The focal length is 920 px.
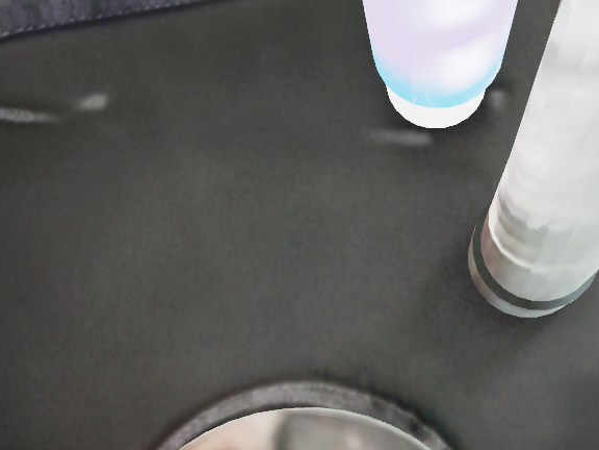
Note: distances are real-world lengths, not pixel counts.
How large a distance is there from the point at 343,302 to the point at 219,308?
0.028m

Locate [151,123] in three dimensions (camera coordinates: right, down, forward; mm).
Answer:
(-35, -24, 220)

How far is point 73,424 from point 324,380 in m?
0.057

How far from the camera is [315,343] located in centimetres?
20.6

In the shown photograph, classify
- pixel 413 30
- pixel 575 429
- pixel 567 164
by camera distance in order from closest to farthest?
1. pixel 567 164
2. pixel 413 30
3. pixel 575 429

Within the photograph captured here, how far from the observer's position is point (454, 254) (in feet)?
0.675

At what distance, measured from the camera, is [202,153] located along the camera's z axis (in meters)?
0.217

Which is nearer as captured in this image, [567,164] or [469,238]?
[567,164]

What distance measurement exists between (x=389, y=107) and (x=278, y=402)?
0.072m

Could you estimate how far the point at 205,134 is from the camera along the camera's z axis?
21.8 cm

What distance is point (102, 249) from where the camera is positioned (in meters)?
0.216

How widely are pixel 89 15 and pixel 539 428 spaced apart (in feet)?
0.469

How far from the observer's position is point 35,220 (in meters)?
0.219

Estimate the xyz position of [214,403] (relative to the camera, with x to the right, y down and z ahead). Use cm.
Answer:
(-1.9, 4.0, 20.6)

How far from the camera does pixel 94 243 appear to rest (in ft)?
0.711

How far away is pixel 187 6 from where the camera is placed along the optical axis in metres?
0.225

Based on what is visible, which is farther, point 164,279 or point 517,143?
point 164,279

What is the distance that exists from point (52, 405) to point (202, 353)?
0.036 m

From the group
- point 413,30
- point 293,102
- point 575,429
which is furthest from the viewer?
point 293,102

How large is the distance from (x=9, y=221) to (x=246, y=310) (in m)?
0.061

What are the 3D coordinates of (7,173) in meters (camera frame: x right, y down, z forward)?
(-0.069, -0.012, 0.223)

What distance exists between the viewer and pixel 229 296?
0.690ft

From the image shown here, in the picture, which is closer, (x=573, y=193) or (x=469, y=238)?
(x=573, y=193)
